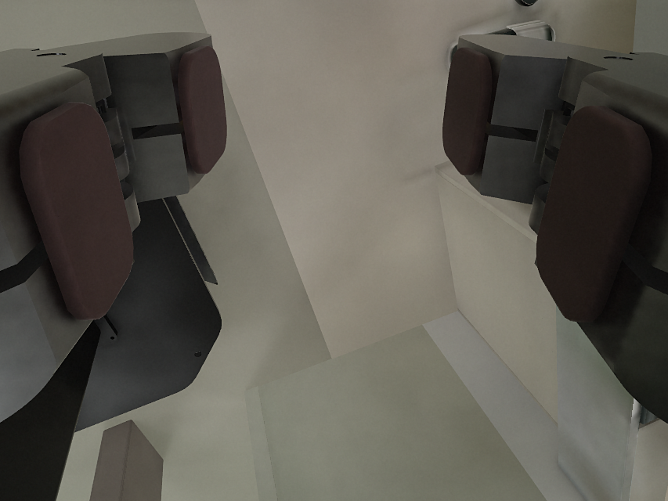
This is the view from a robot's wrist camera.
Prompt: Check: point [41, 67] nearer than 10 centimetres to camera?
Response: Yes

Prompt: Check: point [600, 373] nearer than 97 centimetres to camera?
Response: Yes

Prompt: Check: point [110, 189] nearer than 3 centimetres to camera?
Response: No

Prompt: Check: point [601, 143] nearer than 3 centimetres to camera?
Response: No

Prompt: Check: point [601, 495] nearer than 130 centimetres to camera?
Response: Yes

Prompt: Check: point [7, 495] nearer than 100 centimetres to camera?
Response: Yes

